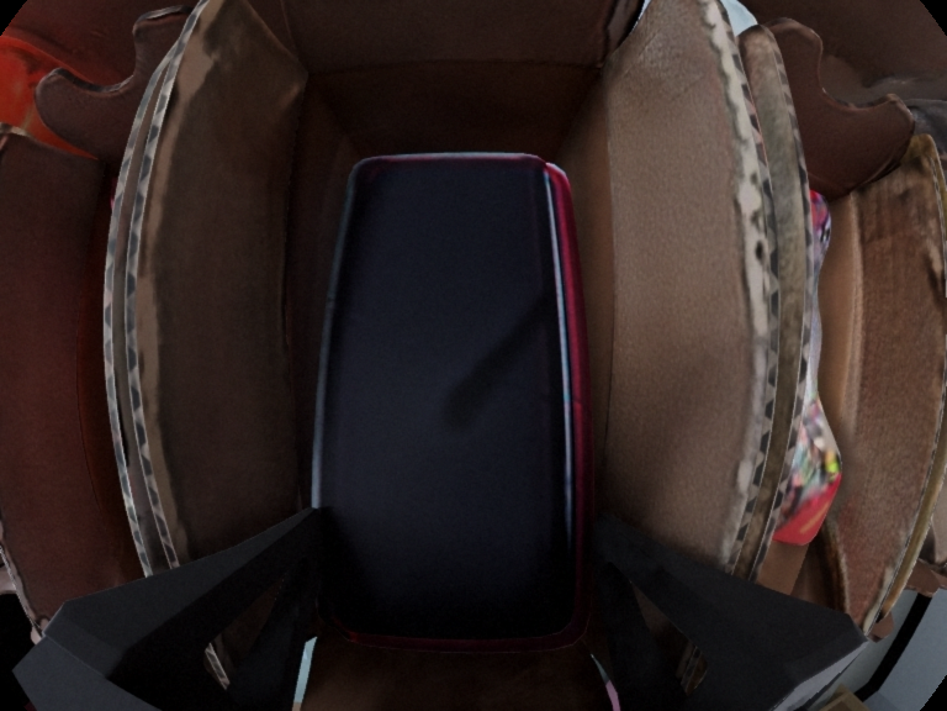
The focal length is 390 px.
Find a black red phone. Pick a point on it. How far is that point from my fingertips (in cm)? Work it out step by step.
Where the fingertips would meet: at (457, 533), depth: about 10.2 cm
Black red phone: at (416, 368), depth: about 11.5 cm
Ahead = object depth - fingertip depth = 11.5 - 10.2 = 1.3 cm
Right of the fingertips: about -1.2 cm
Down from the fingertips: about -4.6 cm
Straight-line distance = sqrt(ahead^2 + right^2 + down^2) = sqrt(1.3^2 + (-1.2)^2 + (-4.6)^2) = 4.9 cm
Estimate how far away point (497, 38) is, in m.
0.095
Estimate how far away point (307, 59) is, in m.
0.095
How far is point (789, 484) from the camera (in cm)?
12.6
